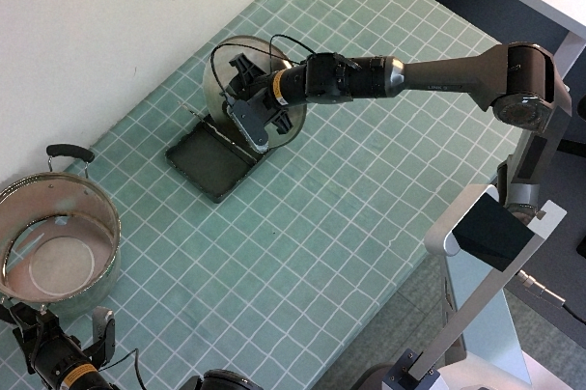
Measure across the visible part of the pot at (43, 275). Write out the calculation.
True span ≈ 24.3 cm
Edges: (32, 174), (68, 319)
Apparent span = √((68 − 32)² + (319 − 174)²) = 149 px
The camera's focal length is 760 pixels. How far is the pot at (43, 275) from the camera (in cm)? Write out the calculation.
Depth = focal length × true span ÷ apparent span = 760 × 24.3 ÷ 149 = 123.9 cm
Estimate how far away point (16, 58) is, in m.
1.105
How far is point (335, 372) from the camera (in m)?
1.978
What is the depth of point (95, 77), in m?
1.302
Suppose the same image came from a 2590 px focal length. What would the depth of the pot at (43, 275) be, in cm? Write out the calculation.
Depth = focal length × true span ÷ apparent span = 2590 × 24.3 ÷ 149 = 422.4 cm
